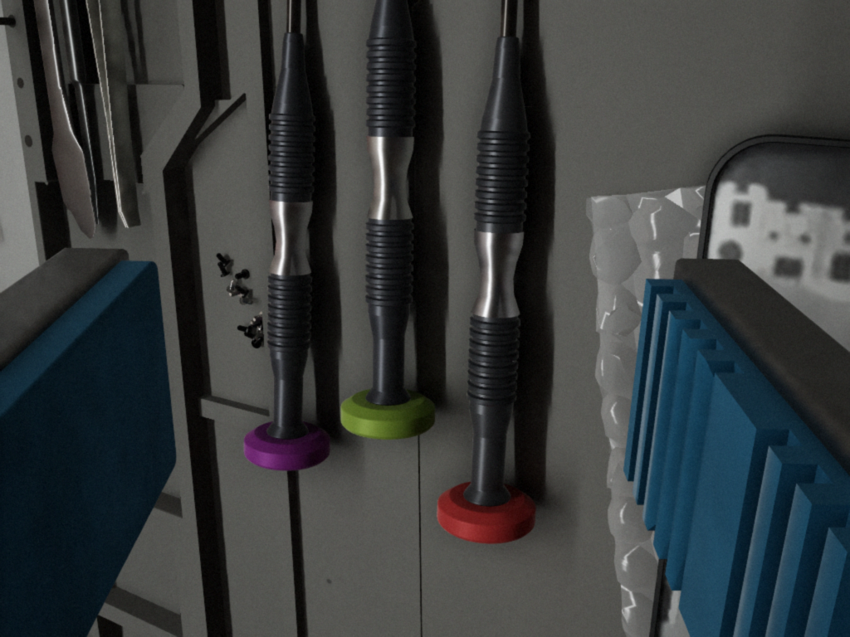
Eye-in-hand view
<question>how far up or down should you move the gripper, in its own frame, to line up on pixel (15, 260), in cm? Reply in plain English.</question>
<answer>For the arm to point straight at pixel (15, 260), its up/down shift in gripper coordinates is 4.4 cm down.</answer>
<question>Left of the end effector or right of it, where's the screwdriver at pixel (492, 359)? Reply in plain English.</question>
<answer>Right.</answer>
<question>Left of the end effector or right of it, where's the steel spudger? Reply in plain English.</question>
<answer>Left.</answer>
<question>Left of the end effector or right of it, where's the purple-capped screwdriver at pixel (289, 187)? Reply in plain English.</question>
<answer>Left.</answer>
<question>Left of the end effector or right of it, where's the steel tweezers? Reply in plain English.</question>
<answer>Left.</answer>
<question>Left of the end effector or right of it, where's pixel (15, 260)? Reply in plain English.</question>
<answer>Left.</answer>
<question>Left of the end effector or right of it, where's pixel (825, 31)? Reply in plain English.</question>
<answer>Right.</answer>
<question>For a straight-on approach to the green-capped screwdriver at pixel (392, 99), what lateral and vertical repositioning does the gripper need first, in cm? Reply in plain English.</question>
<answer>That's 0.4 cm to the left and 1.4 cm up.</answer>
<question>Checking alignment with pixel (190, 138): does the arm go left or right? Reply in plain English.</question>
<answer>I'm going with left.</answer>
